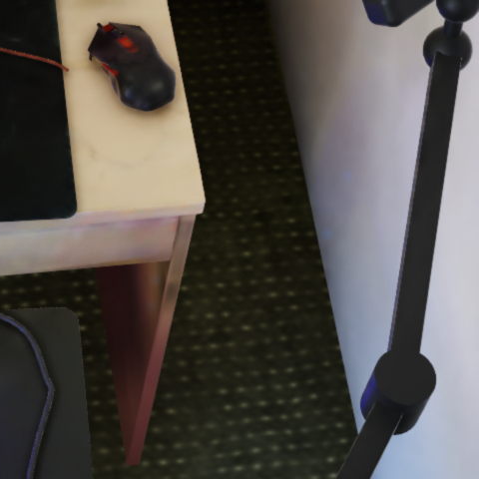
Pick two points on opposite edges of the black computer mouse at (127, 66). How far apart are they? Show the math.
Actual size: about 6.1 cm
Edge pixels: (110, 80), (155, 46)
Size in pixels = sqrt((155 - 110)^2 + (80 - 46)^2) = 56 px
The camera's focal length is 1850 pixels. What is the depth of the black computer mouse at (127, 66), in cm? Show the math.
Distance from the camera = focal length * actual size / size in pixels = 1850 * 6.1 / 56 = 201.5 cm
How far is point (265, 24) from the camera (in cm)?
300.7
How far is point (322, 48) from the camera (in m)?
2.688
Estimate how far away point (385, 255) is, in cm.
243.7
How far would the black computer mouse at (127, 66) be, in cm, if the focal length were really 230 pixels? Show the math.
Distance from the camera = focal length * actual size / size in pixels = 230 * 6.1 / 56 = 25.1 cm
